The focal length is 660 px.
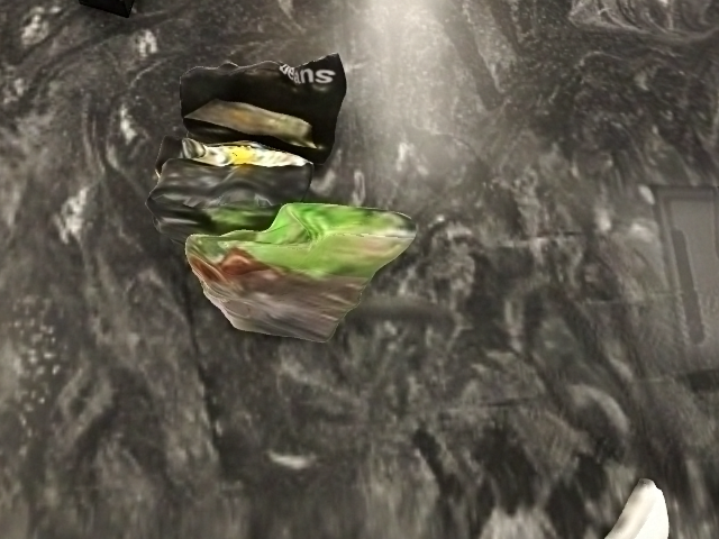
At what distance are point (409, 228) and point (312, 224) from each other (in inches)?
2.54

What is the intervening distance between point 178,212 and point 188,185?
0.020 meters

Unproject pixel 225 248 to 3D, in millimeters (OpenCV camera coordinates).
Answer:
(-88, -14, 433)

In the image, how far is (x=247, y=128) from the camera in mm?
575

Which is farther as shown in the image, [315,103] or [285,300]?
[315,103]

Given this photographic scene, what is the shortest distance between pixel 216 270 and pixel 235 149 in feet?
0.321

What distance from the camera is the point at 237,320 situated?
55.5cm

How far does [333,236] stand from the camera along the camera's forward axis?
0.425m

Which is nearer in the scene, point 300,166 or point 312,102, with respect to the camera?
point 300,166

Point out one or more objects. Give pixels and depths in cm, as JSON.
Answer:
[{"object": "snack bag", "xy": [309, 245], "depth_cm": 43.4}]

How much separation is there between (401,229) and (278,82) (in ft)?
0.612

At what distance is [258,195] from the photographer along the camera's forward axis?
442mm

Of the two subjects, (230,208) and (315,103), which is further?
(315,103)

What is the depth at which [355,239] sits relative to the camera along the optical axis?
1.419 ft

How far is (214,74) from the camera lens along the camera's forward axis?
0.523 meters

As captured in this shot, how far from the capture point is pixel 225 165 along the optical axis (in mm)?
485

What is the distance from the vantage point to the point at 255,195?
441 millimetres

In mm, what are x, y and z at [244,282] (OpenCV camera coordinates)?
(-80, 9, 459)
